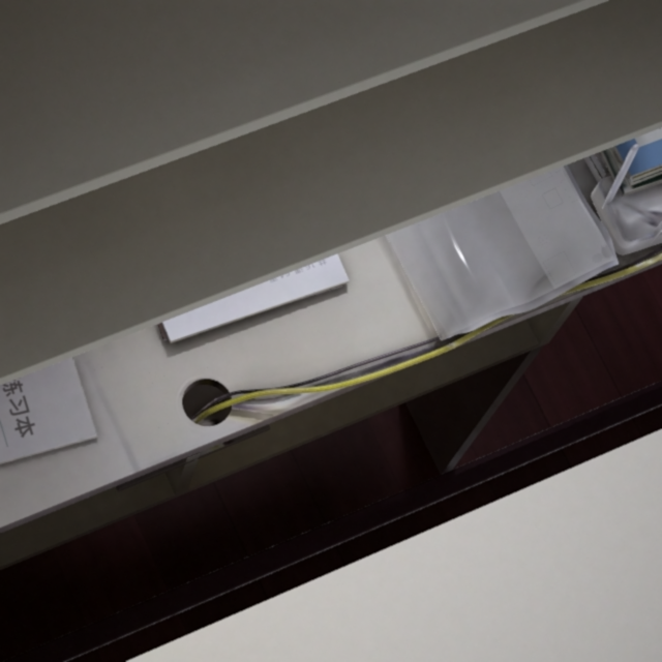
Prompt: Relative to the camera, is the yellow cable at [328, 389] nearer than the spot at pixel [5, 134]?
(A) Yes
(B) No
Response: B

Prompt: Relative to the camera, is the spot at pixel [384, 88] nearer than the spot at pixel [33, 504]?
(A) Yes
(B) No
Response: A

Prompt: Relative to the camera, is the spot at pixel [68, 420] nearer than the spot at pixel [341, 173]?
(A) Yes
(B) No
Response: B

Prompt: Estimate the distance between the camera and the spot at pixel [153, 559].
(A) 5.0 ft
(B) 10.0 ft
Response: B

